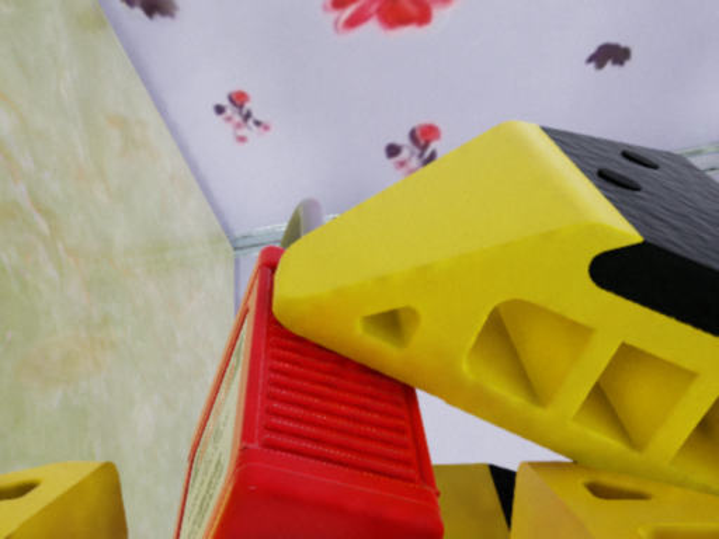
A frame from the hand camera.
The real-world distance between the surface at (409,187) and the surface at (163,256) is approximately 50.6 centimetres.
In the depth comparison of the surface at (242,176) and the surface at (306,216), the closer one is the surface at (306,216).
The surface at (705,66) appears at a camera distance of 71.3 centimetres.
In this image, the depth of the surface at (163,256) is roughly 57.4 centimetres.
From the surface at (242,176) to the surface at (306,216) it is 65.5 centimetres.
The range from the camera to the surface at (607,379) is 8.6 centimetres.
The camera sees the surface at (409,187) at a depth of 9.3 centimetres.
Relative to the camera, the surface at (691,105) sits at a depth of 75.7 centimetres.
